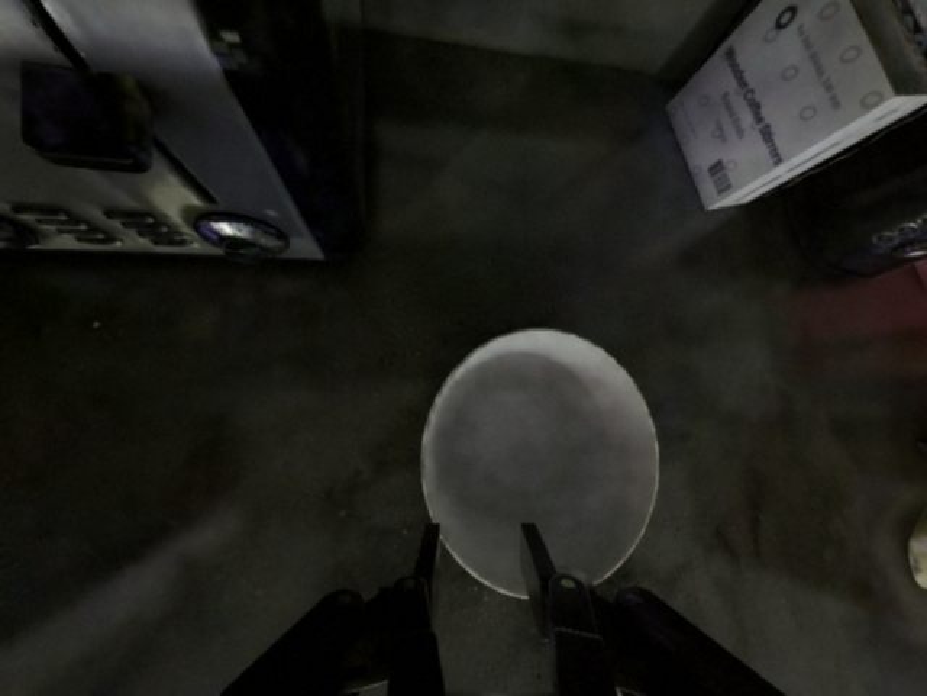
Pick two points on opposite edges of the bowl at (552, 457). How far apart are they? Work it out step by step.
Actual span ≈ 17.1 cm
Edges: (422, 483), (656, 438)
Apparent span = √((656 − 422)² + (483 − 438)²) = 238 px
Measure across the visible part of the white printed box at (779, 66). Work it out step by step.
Actual span ≈ 15.5 cm
Edges: (750, 13), (828, 156)
Apparent span = √((828 − 750)² + (156 − 13)²) = 163 px
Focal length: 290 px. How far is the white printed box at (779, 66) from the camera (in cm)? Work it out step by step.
Depth = focal length × actual span / apparent span = 290 × 15.5 / 163 = 27.6 cm
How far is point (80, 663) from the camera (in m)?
0.18
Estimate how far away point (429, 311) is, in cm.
26.1
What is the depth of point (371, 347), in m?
0.24
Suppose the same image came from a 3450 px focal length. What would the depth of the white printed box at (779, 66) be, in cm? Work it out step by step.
Depth = focal length × actual span / apparent span = 3450 × 15.5 / 163 = 328.1 cm
